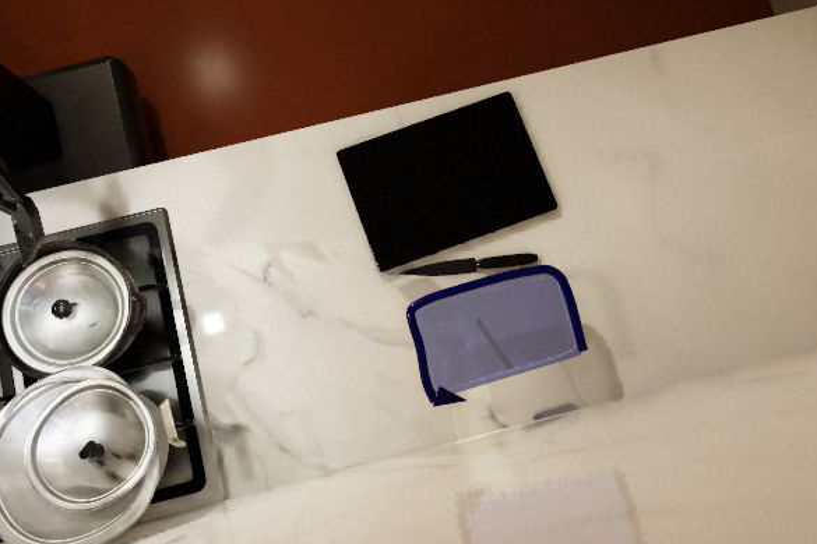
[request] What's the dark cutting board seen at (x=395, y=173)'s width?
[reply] 22.9 centimeters
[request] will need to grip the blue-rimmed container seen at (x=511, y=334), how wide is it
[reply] 15.9 centimeters
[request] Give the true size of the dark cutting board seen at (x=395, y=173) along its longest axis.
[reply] 32.9 centimeters
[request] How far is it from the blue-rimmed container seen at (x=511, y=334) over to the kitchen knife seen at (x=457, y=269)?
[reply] 15.4 centimeters
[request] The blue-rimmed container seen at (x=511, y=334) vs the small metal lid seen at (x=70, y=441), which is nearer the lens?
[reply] the small metal lid
